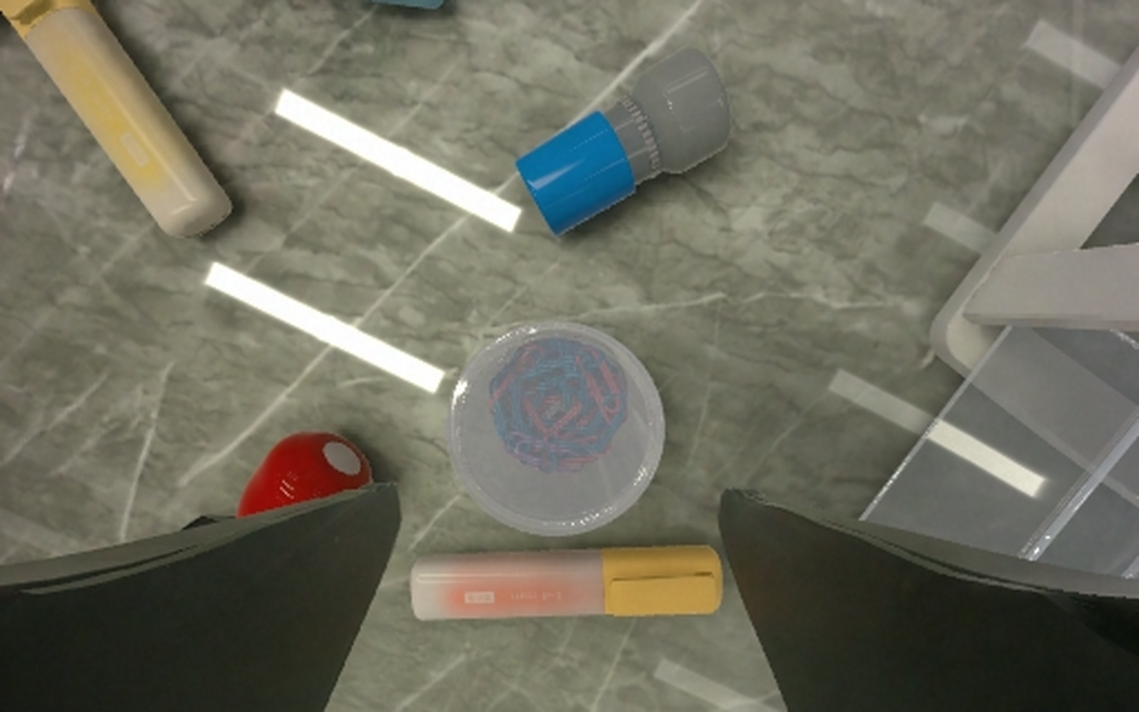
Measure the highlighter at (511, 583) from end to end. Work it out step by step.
Physical size ≈ 7.1 cm
Edges: (411, 587), (602, 581)
Apparent size = √((602 - 411)² + (587 - 581)²) = 191 px
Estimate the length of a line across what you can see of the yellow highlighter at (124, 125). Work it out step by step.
Physical size ≈ 2.3 cm
Edges: (100, 143), (159, 100)
Apparent size = √((159 - 100)² + (143 - 100)²) = 73 px
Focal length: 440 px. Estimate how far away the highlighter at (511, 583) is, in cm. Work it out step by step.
Depth = focal length × physical size / apparent size = 440 × 7.1 / 191 = 16.4 cm
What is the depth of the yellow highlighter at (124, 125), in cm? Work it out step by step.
Depth = focal length × physical size / apparent size = 440 × 2.3 / 73 = 13.9 cm
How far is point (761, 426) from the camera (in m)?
0.17
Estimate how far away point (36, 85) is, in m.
0.16
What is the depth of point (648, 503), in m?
0.17
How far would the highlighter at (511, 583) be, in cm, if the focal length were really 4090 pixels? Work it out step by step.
Depth = focal length × physical size / apparent size = 4090 × 7.1 / 191 = 152.0 cm
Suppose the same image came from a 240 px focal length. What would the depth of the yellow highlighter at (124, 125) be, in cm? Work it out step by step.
Depth = focal length × physical size / apparent size = 240 × 2.3 / 73 = 7.6 cm
